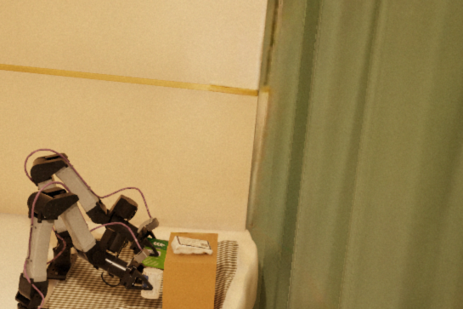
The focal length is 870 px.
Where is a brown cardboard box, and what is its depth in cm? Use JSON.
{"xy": [183, 281], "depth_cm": 265.1}
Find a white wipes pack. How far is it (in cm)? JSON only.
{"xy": [196, 245], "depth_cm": 268.7}
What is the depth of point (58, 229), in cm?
301.1
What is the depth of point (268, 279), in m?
3.689
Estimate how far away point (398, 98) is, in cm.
323.8
